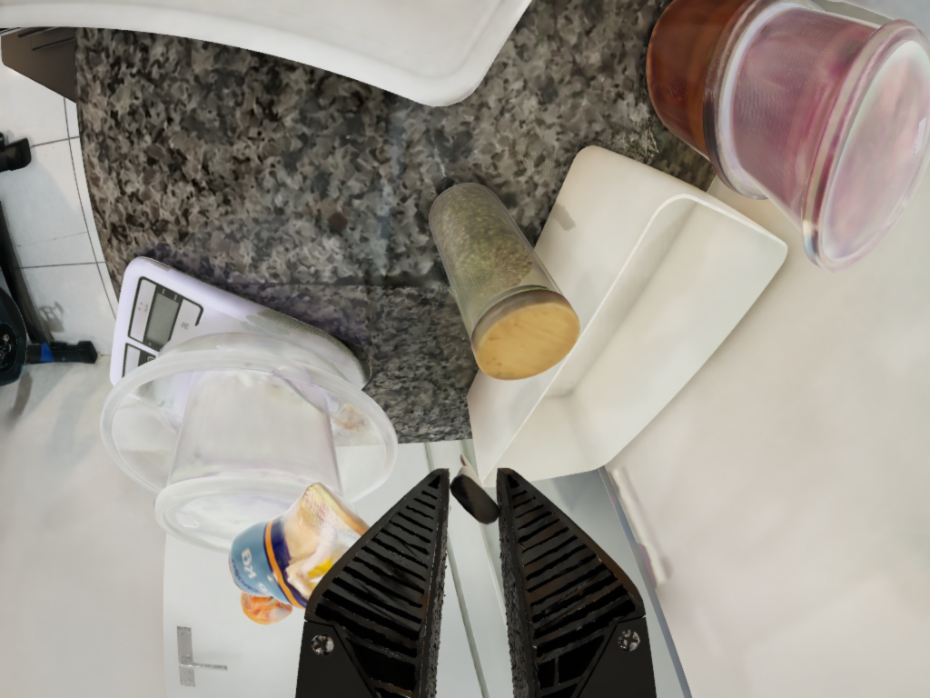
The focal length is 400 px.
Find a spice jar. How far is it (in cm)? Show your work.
Location: (550, 334)
Endpoints: (475, 359), (573, 310)
Span in the image = √((573 − 475)² + (359 − 310)²) = 110 px
True span ≈ 5.1 cm
Distance = focal length × true span ÷ span in the image = 400 × 5.1 ÷ 110 = 18.5 cm
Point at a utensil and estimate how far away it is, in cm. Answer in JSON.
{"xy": [469, 499], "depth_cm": 9.6}
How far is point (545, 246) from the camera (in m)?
0.290
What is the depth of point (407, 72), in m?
0.153
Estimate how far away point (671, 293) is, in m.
0.346
